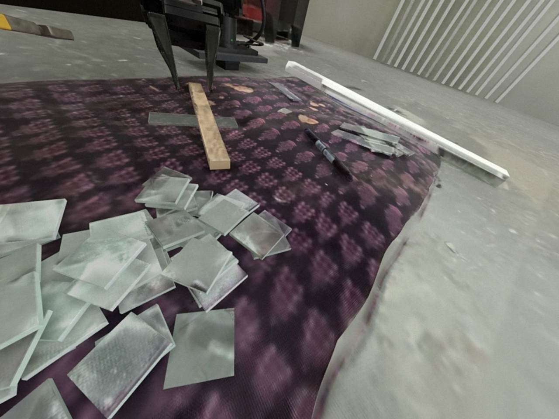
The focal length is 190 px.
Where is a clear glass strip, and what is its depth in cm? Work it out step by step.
Position in the image: (389, 140)
Opposite edges: (340, 126), (398, 141)
Apparent size = √((398 - 340)² + (141 - 126)²) = 60 px
Real size ≈ 10.1 cm
Distance from the camera = focal length × real size / apparent size = 190 × 10.1 / 60 = 32.0 cm
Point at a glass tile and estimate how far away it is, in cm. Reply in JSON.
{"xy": [103, 378], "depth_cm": 7.2}
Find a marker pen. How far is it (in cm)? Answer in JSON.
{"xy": [320, 145], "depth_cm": 25.3}
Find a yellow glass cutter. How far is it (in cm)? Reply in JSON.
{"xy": [56, 33], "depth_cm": 14.8}
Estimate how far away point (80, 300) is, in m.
0.09
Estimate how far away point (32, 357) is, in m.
0.07
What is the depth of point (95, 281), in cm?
8.7
